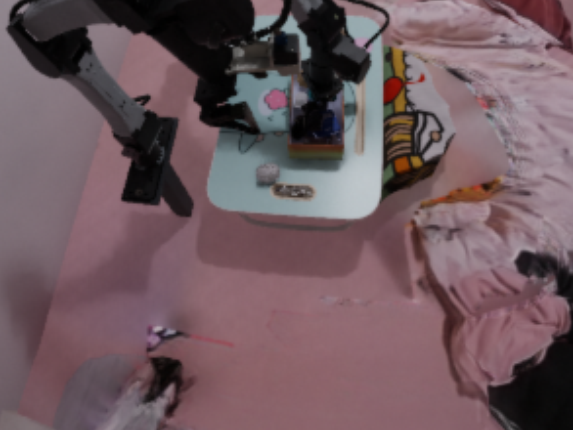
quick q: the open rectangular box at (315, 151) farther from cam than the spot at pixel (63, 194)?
no
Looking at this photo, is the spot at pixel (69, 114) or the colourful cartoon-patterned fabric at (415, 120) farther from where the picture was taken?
spot at pixel (69, 114)
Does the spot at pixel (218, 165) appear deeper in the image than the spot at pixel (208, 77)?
yes
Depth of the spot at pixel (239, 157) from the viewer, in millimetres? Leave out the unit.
1067
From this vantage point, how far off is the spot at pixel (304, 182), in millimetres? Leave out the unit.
1035
